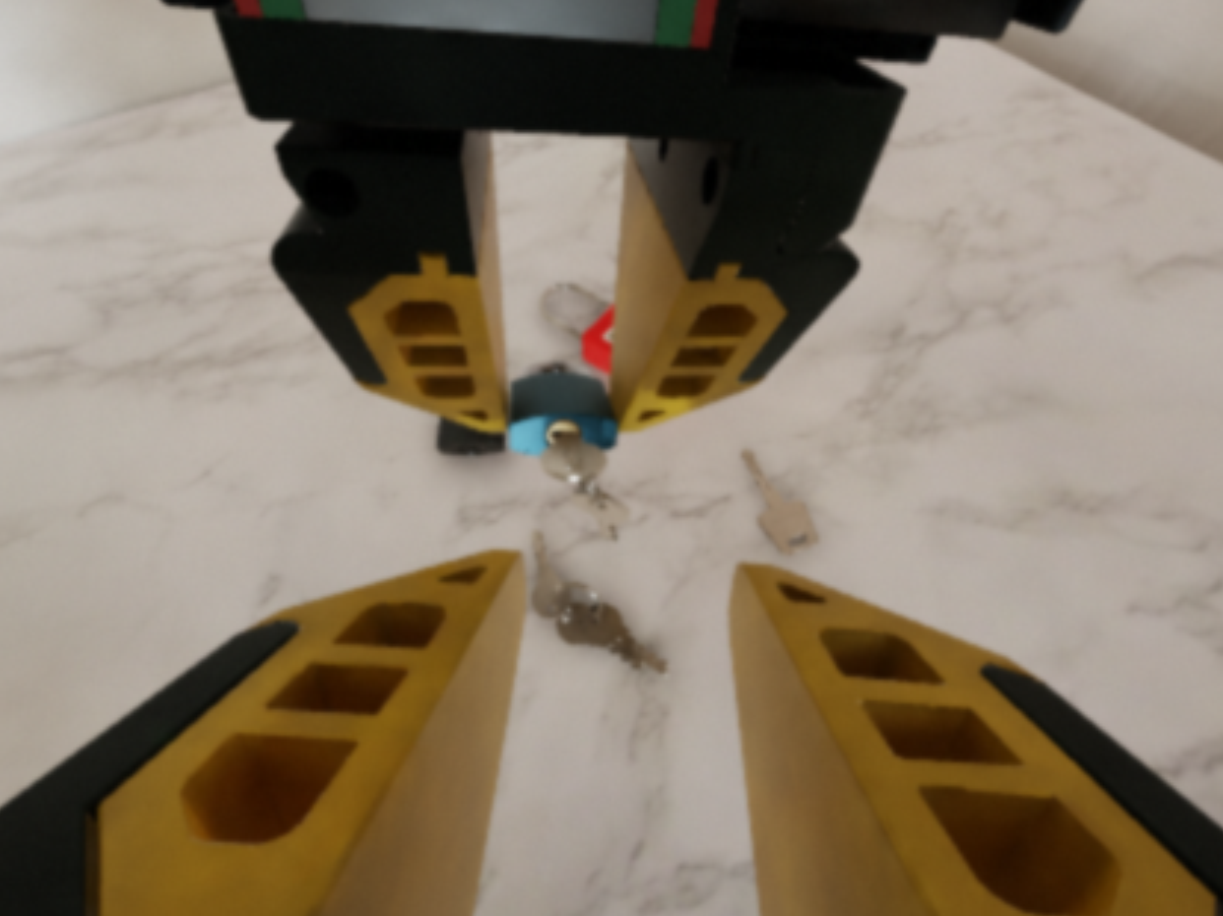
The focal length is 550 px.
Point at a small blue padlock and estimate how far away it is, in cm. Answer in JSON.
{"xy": [562, 394], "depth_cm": 13.0}
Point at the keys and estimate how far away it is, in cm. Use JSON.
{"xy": [586, 456], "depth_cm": 11.4}
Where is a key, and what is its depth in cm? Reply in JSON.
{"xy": [784, 521], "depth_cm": 24.3}
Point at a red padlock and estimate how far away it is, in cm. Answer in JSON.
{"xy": [595, 335], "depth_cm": 27.6}
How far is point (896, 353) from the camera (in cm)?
29.5
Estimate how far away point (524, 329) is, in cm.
30.6
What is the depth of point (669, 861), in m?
0.184
